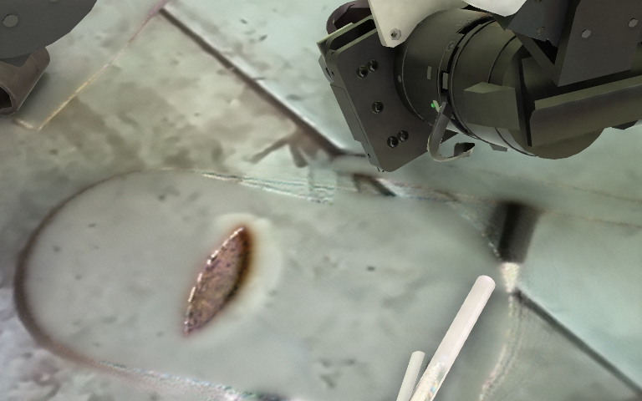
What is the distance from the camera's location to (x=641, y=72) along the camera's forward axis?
0.725 m

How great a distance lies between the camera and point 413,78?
784 mm

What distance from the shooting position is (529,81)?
2.328ft

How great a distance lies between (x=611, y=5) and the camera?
666mm

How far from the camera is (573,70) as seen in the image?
0.683 metres

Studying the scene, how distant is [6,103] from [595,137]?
358mm

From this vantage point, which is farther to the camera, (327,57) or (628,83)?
(327,57)

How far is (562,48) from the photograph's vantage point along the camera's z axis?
0.675 meters

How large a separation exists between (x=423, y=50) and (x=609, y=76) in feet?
0.315

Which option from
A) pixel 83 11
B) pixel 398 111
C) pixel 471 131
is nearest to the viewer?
pixel 83 11

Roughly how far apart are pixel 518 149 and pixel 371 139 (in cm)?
9.9

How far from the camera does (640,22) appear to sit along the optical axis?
0.681 meters

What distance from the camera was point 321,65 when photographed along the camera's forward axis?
894 mm

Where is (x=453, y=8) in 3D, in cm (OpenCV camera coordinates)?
(6.3, -9.1, 80.2)

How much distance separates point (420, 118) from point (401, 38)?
4.0 cm

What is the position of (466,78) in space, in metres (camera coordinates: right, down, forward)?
(0.063, -0.053, 0.737)

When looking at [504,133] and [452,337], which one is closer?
[504,133]
